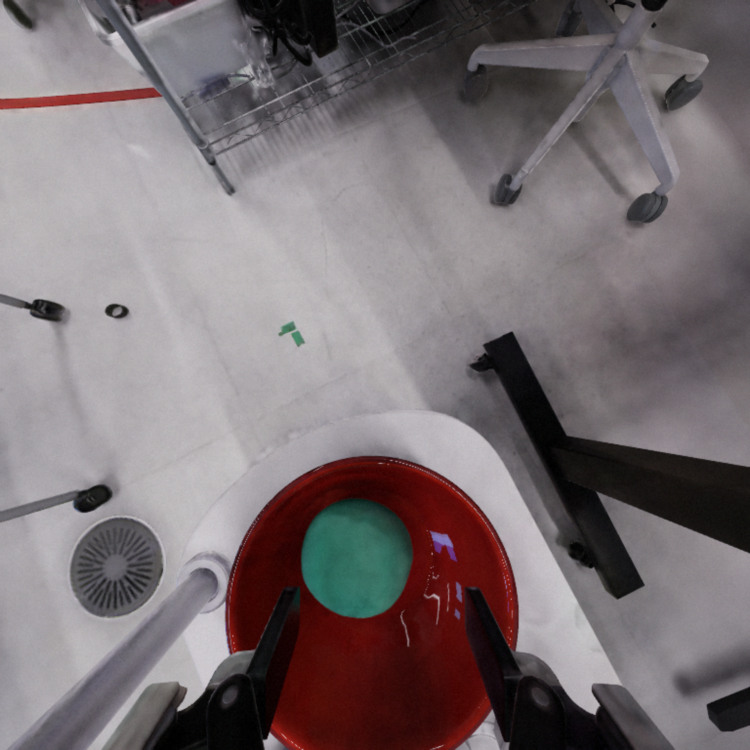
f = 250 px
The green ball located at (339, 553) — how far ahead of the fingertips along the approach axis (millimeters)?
7 millimeters
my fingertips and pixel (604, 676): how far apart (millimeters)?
234 millimeters
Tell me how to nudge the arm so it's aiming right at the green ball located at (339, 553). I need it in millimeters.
22 millimeters to the left; 13 millimeters up
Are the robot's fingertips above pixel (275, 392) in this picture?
no
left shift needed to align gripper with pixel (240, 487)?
yes
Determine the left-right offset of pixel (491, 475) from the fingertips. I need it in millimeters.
97 millimeters to the right
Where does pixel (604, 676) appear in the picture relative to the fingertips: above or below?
below
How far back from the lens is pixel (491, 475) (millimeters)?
219 millimeters
